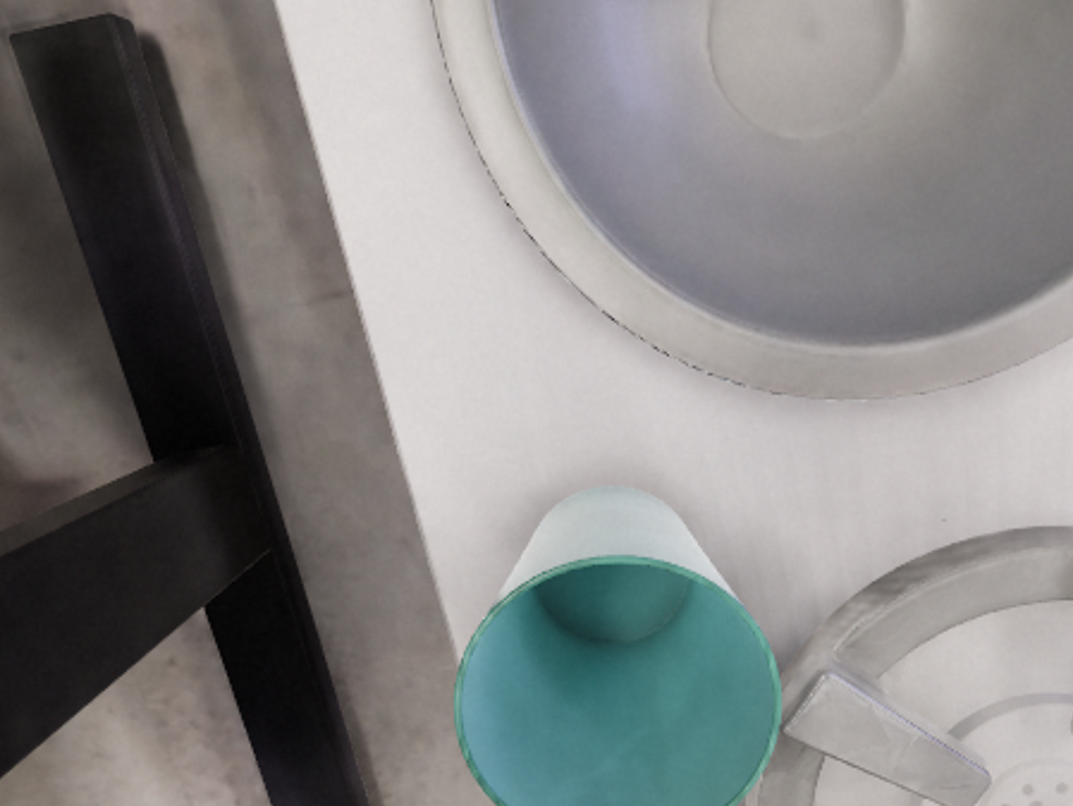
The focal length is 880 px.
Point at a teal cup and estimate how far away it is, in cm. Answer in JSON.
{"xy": [682, 713], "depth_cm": 16.4}
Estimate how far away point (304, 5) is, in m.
0.17
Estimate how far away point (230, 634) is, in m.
0.65
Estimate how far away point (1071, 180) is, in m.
0.20
